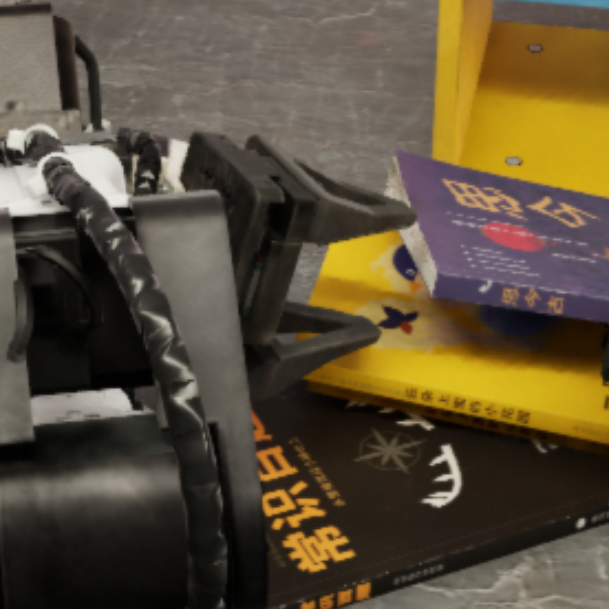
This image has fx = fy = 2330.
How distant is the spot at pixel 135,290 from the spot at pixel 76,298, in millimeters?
approx. 63 millimetres
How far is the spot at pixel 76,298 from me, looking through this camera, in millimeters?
approx. 679 millimetres
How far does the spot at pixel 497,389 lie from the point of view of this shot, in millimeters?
approx. 1090 millimetres
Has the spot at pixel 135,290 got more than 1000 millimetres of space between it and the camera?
no
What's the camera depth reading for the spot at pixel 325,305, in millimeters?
approx. 1128 millimetres
